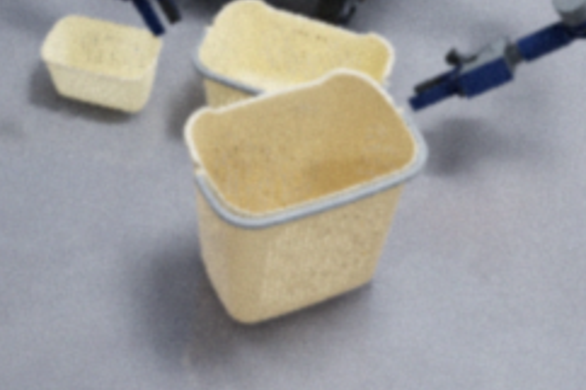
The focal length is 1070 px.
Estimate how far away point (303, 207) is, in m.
1.501
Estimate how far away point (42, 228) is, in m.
1.878
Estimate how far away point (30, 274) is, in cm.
180.9
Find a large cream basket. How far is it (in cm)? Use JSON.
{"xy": [255, 274], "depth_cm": 160.8}
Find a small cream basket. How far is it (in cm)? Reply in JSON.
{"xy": [134, 83], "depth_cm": 198.1}
